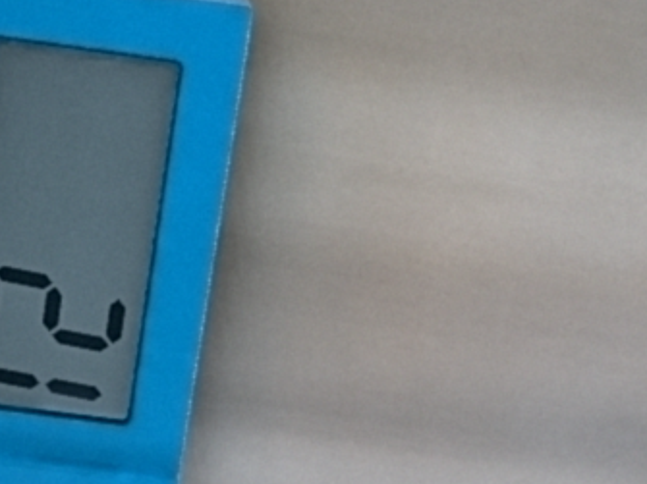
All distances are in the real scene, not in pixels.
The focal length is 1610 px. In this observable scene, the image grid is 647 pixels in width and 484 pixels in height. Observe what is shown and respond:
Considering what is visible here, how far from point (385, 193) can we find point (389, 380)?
24 millimetres

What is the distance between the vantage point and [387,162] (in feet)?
0.628

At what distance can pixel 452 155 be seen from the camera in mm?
192

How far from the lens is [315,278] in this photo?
195 millimetres

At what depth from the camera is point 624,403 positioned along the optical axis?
0.669 feet

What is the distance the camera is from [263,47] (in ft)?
0.609

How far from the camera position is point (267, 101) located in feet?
0.616

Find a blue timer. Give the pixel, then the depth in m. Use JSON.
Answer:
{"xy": [91, 174], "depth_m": 0.174}

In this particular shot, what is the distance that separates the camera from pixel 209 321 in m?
0.195

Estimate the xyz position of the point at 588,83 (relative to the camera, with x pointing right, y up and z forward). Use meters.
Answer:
(0.031, 0.019, 0.191)

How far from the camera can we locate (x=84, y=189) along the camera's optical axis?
0.573 feet

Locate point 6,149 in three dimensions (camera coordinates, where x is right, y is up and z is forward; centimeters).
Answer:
(-3.4, 1.0, 17.2)
